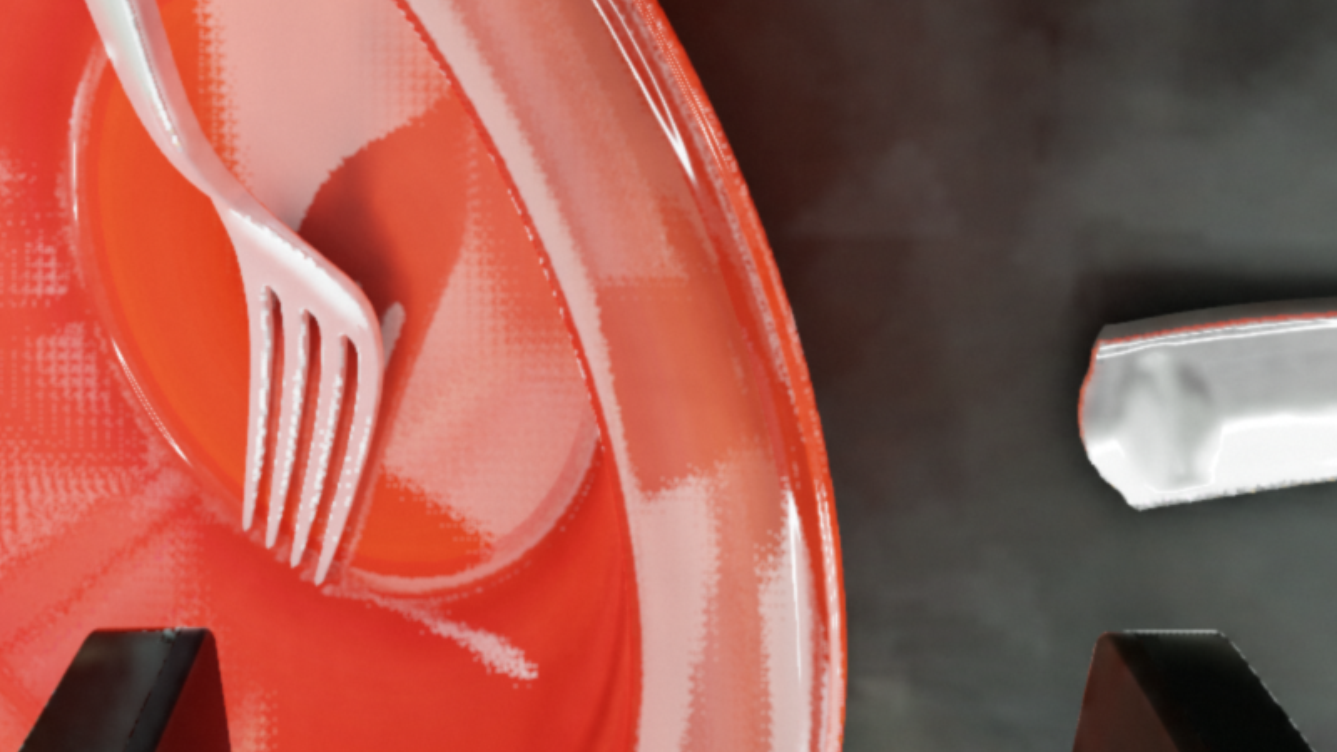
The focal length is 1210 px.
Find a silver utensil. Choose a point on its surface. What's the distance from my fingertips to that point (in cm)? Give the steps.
Where the fingertips would meet: at (650, 713), depth ≈ 7.8 cm
Silver utensil: at (1269, 411), depth ≈ 10.5 cm
Ahead = object depth − fingertip depth = 10.5 − 7.8 = 2.7 cm
Right of the fingertips ≈ 5.5 cm
Down from the fingertips ≈ -1.5 cm
Total distance = √(ahead² + right² + down²) = √(2.7² + 5.5² + (-1.5)²) = 6.3 cm
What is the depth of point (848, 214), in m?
0.125
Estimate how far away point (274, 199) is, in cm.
16.4
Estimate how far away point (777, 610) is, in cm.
8.2
